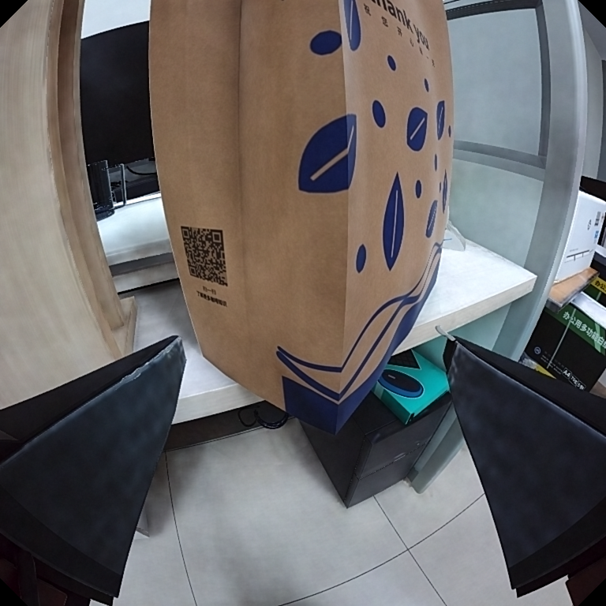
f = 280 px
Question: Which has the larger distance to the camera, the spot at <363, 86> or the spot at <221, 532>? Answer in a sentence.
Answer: For the spot at <363, 86> versus the spot at <221, 532>, the deeper object is the spot at <221, 532>.

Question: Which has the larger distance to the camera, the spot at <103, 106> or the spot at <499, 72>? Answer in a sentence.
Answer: For the spot at <103, 106> versus the spot at <499, 72>, the deeper object is the spot at <103, 106>.

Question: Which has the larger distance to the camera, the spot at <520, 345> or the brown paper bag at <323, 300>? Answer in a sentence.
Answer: For the spot at <520, 345> versus the brown paper bag at <323, 300>, the deeper object is the spot at <520, 345>.

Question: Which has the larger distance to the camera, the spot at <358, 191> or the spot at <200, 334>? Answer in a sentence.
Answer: For the spot at <358, 191> versus the spot at <200, 334>, the deeper object is the spot at <200, 334>.

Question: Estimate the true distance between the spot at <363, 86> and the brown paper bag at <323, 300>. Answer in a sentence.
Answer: Between the spot at <363, 86> and the brown paper bag at <323, 300>, the distance is 81 millimetres.

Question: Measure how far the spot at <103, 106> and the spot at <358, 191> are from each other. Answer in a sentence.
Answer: The spot at <103, 106> and the spot at <358, 191> are 620 millimetres apart.

